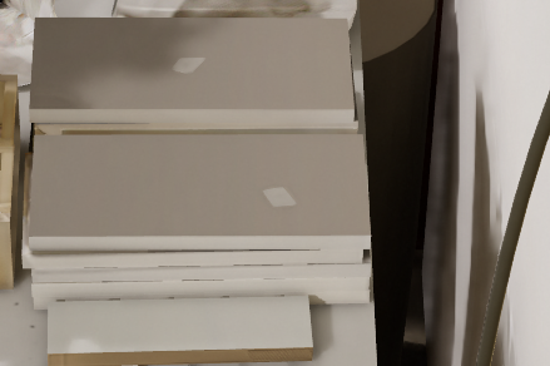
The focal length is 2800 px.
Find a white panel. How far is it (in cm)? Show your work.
Position in the image: (179, 285)
Endpoints: (31, 287), (369, 287)
Span in the image = 369 − 31 = 338 px
True span ≈ 32.3 cm
Depth = focal length × true span ÷ span in the image = 2800 × 32.3 ÷ 338 = 267.6 cm
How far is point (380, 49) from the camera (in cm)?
340.8
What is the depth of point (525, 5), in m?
2.677
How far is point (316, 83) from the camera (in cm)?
282.3
